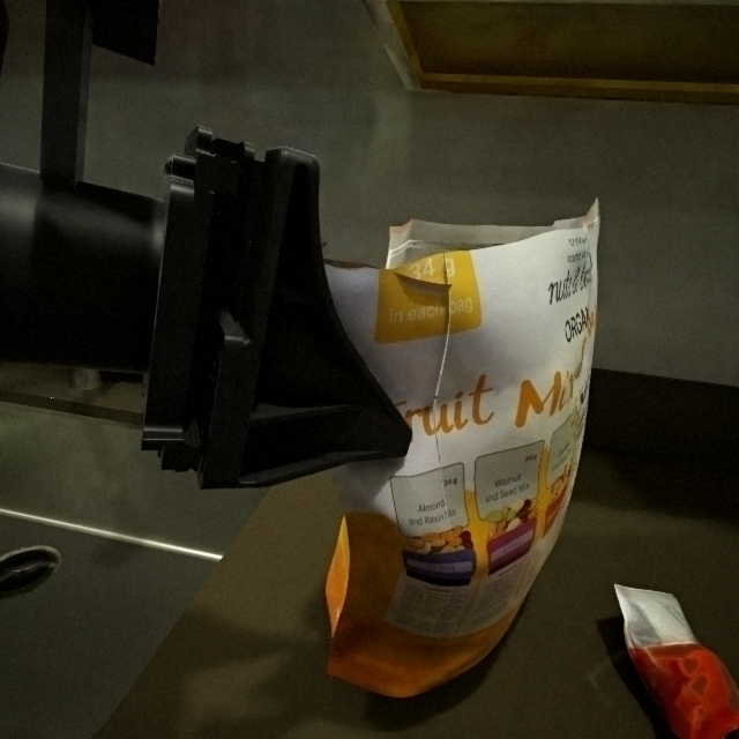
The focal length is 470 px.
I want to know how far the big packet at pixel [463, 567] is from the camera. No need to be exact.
The depth is 9 inches.
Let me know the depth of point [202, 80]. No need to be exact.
Depth: 25 inches.
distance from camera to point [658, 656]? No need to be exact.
Approximately 12 inches.
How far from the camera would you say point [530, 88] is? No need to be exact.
Close to 22 inches.
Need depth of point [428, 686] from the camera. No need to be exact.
Estimated at 11 inches.
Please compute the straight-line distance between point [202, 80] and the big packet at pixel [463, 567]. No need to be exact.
It comes to 27 inches.
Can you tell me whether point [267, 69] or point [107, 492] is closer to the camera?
Pretty sure it's point [267, 69].
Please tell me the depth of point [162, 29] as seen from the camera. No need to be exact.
Roughly 25 inches.
